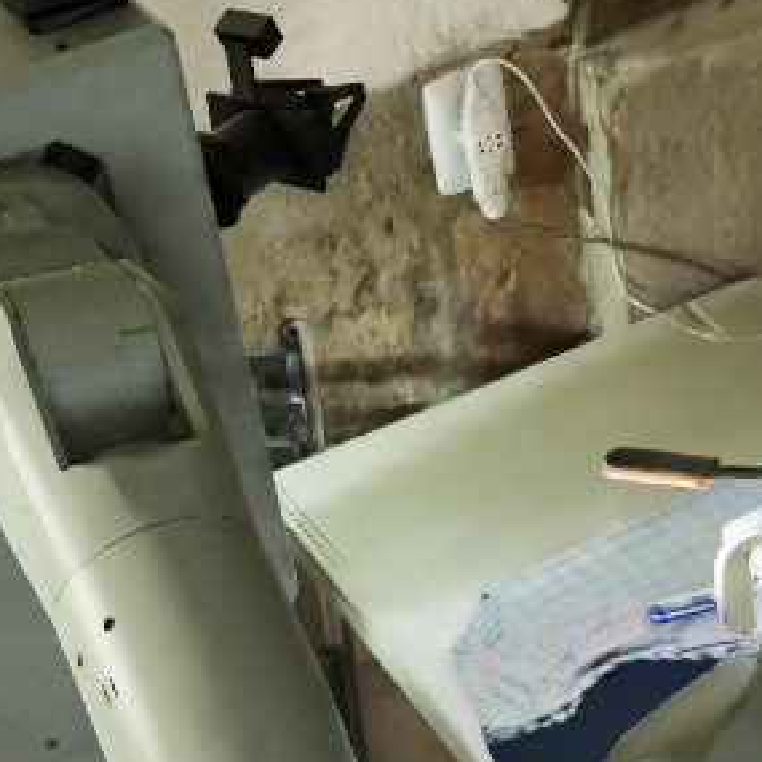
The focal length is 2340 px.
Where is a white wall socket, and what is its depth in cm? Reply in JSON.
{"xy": [445, 89], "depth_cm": 214.0}
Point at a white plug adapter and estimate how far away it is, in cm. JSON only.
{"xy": [479, 145], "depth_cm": 214.6}
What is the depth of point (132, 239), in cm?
135.6
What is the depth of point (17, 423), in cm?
119.0
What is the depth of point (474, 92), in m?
2.13
